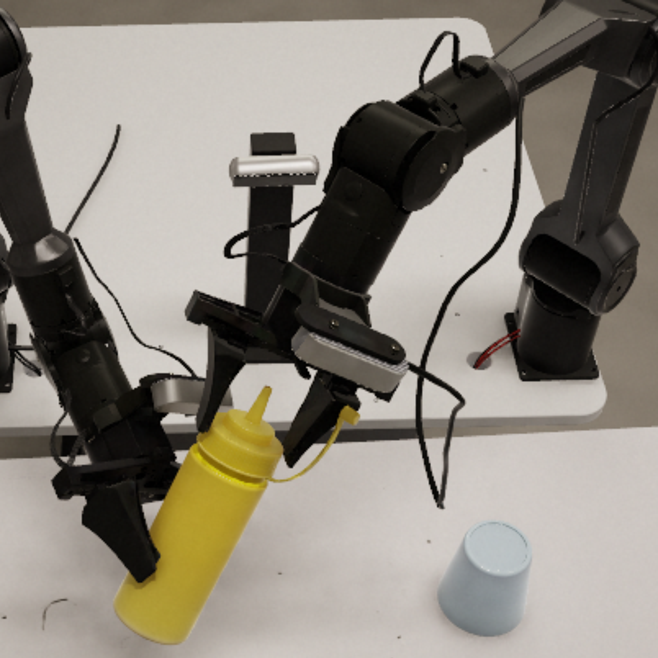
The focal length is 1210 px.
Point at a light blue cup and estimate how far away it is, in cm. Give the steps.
Position in the image: (468, 603)
Opposite edges: (476, 634), (492, 520)
Apparent size = √((492 - 476)² + (634 - 520)²) = 115 px
Real size ≈ 10.0 cm
Distance from the camera = focal length · real size / apparent size = 1210 · 10.0 / 115 = 105.2 cm
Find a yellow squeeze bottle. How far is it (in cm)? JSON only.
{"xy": [210, 511], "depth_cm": 86.7}
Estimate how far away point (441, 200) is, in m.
1.413
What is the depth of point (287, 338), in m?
0.819
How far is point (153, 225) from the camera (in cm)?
139.4
